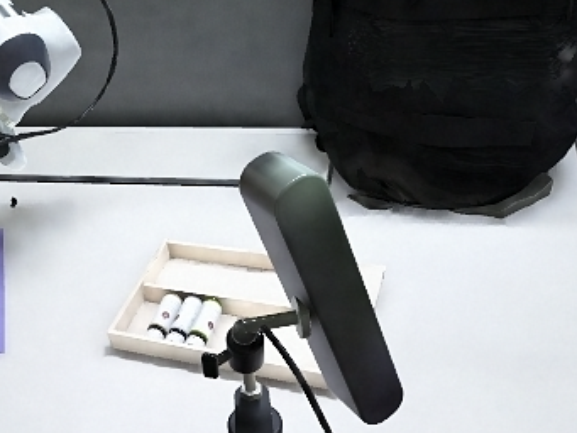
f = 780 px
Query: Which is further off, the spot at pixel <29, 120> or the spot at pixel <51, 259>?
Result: spot at pixel <29, 120>
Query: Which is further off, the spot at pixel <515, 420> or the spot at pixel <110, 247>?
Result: spot at pixel <110, 247>
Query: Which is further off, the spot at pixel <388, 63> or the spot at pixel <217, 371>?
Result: spot at pixel <388, 63>
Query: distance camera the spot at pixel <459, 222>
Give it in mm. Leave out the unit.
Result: 1049
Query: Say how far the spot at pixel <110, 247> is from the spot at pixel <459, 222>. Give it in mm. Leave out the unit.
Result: 459
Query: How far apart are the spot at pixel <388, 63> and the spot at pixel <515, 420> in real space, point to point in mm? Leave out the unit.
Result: 476
